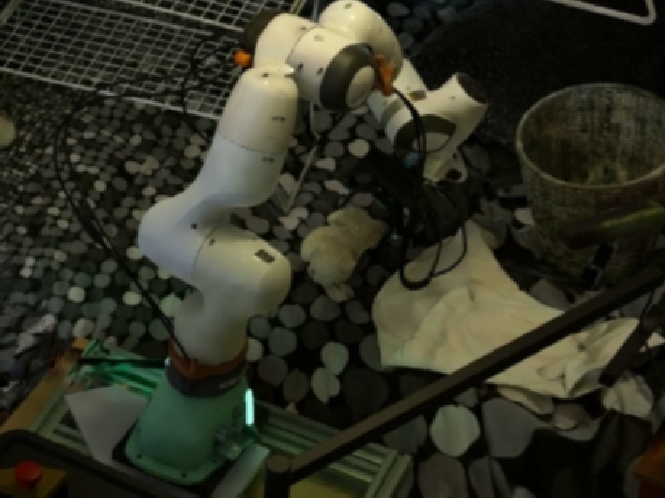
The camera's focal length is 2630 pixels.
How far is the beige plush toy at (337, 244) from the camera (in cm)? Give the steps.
Real size: about 8.8 cm
Edges: (318, 228), (357, 261)
Apparent size = sqrt((357 - 318)^2 + (261 - 228)^2) = 51 px
Depth = focal length * real size / apparent size = 2630 * 8.8 / 51 = 453.8 cm
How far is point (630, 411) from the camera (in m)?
4.228
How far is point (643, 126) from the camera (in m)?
4.539
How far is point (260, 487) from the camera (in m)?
4.126
